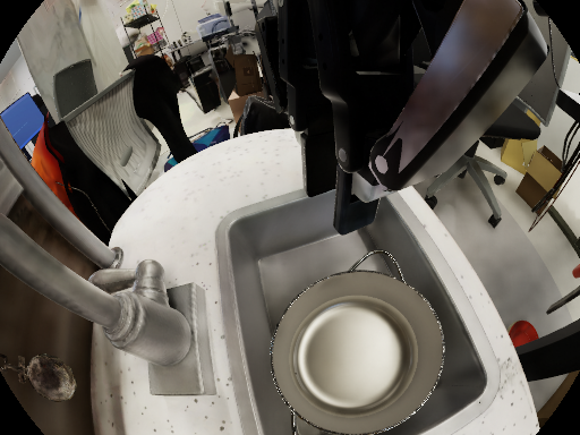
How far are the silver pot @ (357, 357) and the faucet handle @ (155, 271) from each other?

18.9 cm

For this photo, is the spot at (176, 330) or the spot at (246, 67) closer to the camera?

The spot at (176, 330)

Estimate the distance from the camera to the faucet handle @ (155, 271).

14.4 cm

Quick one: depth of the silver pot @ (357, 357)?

17.8 cm

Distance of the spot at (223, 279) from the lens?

18.1 cm

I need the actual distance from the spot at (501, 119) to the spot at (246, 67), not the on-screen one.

122.4 cm

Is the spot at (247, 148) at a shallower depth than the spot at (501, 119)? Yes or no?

Yes

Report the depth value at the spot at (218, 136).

140.3 cm

